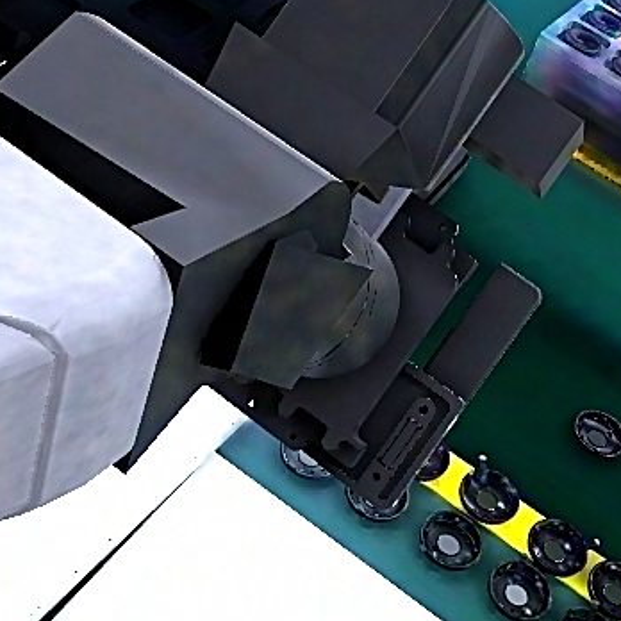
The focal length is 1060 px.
### Checking: how far is the white sheet at (220, 605) from my camera right now in cm? Number only.
62.4

### Which is nearer in depth, the spot at (172, 257) or the spot at (277, 586)?
spot at (172, 257)

### The spot at (143, 43) or the spot at (493, 45): which one is farther away from the camera?
spot at (143, 43)

### In this photo, does the spot at (504, 441) lie less than 100 centimetres from the point the shot was taken from? (Y/N)
Y

### How far away from the viewer does the spot at (523, 359) sit in cm? Number only.
82.6

### I'm wondering how far the spot at (172, 257) is from the white sheet at (220, 605). Answer in cm. Number only.
48.1

### I'd like the distance from the camera to the spot at (2, 259). Answer in cm. Number only.
16.9

